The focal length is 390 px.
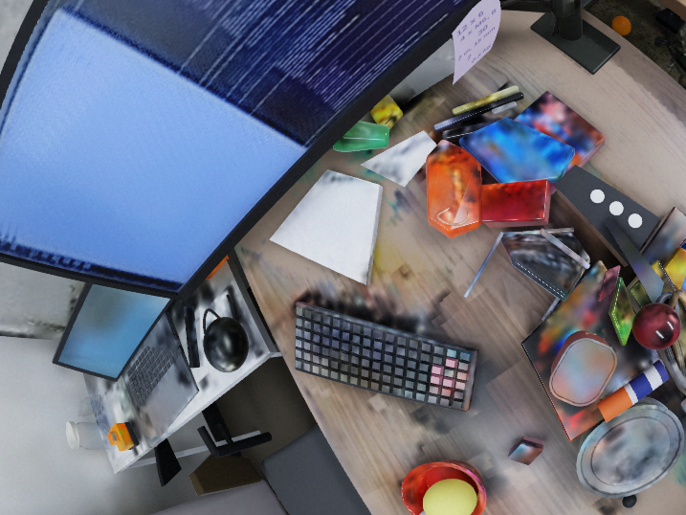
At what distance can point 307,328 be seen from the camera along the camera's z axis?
1.980 feet

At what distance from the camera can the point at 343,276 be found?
601 millimetres

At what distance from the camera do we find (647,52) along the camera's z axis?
918 millimetres

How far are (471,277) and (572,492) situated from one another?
33.1 cm

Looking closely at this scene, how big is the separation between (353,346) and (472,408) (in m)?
0.188

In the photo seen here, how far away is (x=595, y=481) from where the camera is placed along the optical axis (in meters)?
0.328

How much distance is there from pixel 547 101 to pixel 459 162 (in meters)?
0.148

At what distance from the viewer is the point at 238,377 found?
734 millimetres

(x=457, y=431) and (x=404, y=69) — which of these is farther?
(x=457, y=431)

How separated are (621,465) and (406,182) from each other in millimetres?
480

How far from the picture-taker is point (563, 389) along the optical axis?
0.323 m

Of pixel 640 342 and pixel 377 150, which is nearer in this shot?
pixel 640 342

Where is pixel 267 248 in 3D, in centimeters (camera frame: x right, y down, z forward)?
(-13.7, -1.5, 69.3)

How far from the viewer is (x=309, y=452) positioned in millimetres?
858

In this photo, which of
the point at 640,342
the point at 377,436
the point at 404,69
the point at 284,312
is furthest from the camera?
the point at 284,312

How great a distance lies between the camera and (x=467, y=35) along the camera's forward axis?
40.3cm

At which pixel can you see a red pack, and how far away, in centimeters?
[500,202], 43.5 centimeters

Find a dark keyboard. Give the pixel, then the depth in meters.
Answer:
[428,370], 0.487 meters

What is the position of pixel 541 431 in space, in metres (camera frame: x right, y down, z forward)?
(0.245, 0.227, 0.417)
